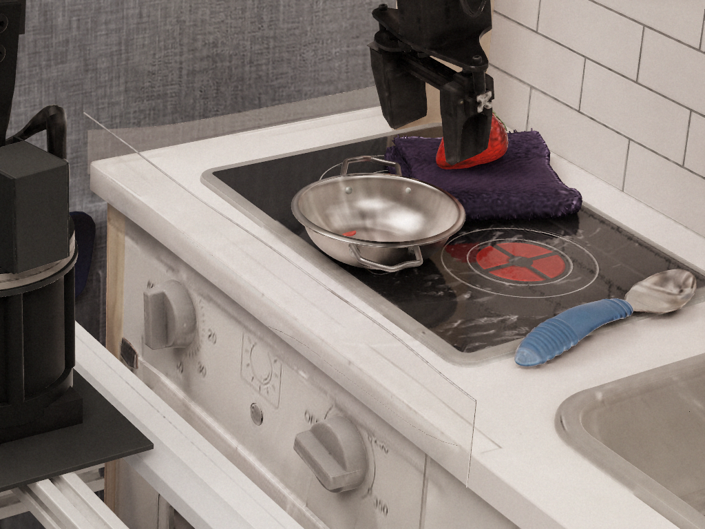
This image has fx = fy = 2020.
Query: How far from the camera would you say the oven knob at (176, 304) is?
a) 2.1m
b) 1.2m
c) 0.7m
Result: b)
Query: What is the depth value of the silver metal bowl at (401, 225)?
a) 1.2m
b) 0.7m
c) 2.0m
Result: a)
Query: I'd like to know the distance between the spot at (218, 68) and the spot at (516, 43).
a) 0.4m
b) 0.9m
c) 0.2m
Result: c)
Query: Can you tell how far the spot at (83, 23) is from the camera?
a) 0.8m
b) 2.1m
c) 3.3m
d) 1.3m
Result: d)
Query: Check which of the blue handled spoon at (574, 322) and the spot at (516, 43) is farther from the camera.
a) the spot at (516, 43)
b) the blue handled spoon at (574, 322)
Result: a)
